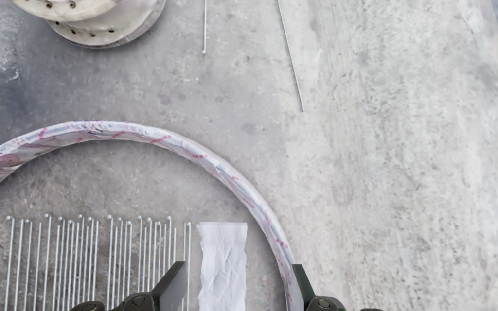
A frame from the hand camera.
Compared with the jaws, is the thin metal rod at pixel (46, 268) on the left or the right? Left
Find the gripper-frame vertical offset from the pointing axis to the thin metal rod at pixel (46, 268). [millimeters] Down by 62 mm
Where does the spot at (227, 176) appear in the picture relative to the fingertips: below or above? Above
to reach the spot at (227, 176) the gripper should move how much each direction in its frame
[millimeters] Left by 19 mm, up by 58 mm and forward by 85 mm
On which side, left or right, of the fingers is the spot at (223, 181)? Left
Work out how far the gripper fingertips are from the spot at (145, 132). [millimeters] 173 mm
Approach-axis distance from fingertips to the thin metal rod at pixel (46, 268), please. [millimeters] 118 mm
